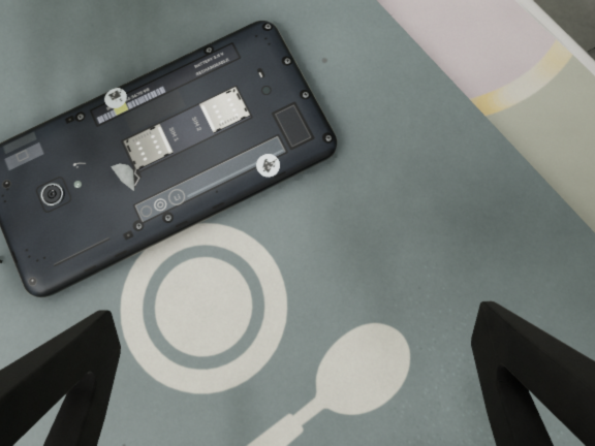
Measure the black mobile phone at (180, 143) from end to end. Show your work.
Physical size ≈ 15.0 cm
Endpoints: (2, 230), (307, 83)
Apparent size = √((307 - 2)² + (230 - 83)²) = 339 px
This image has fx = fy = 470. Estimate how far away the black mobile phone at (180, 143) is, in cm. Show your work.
Distance = focal length × physical size / apparent size = 470 × 15.0 / 339 = 20.8 cm
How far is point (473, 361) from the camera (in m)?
0.198
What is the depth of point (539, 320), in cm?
20.0
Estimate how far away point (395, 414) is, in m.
0.195
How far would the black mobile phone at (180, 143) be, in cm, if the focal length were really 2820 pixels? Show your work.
Distance = focal length × physical size / apparent size = 2820 × 15.0 / 339 = 124.8 cm
